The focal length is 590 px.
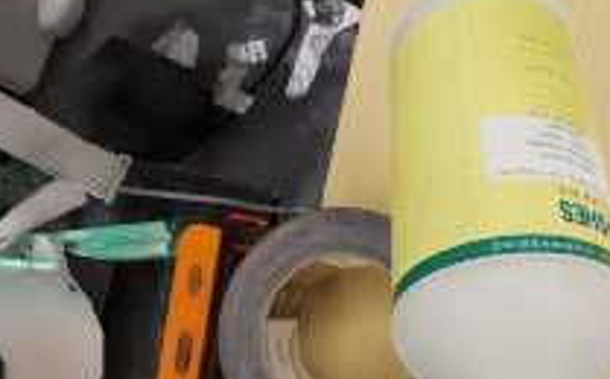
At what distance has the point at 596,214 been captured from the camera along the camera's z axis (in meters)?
0.148

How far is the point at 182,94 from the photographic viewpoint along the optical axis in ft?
1.559

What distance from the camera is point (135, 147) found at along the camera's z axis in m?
0.480

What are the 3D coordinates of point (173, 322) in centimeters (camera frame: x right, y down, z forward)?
(-9.6, 10.3, 45.4)

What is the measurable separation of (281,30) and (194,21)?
0.078 metres

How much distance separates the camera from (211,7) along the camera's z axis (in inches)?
21.23

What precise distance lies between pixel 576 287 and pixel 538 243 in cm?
1.4

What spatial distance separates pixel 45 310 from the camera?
0.436 meters

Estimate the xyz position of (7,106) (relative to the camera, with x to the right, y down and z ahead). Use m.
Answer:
(-0.218, -0.056, 0.499)

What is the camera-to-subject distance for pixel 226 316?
0.302 meters

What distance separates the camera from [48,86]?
57.7 centimetres

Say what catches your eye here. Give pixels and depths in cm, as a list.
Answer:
- dark grey tape roll (261, 275): 30.0 cm
- spray bottle (503, 120): 16.3 cm

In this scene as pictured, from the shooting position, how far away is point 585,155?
0.529 ft
